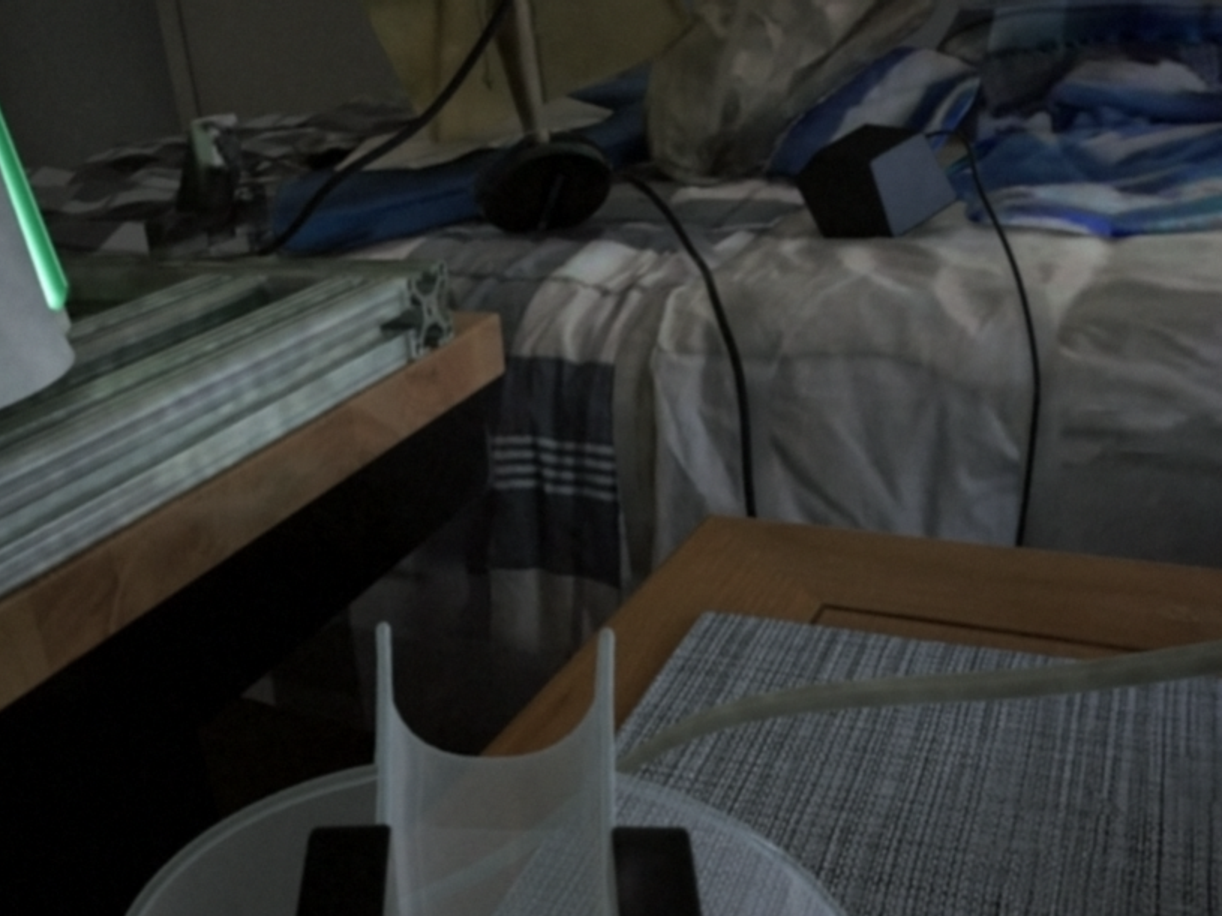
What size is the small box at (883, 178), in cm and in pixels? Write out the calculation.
True size: about 10.3 cm
Edge pixels: (812, 218), (933, 152)
Size in the image = sqrt((933 - 812)^2 + (218 - 152)^2) = 138 px
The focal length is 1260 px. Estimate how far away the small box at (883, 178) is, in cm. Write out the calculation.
Distance from the camera = focal length * true size / size in the image = 1260 * 10.3 / 138 = 94.0 cm
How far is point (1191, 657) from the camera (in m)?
0.18
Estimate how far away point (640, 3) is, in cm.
134.3
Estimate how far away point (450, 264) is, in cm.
102.9
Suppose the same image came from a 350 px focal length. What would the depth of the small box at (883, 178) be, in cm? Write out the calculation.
Distance from the camera = focal length * true size / size in the image = 350 * 10.3 / 138 = 26.1 cm
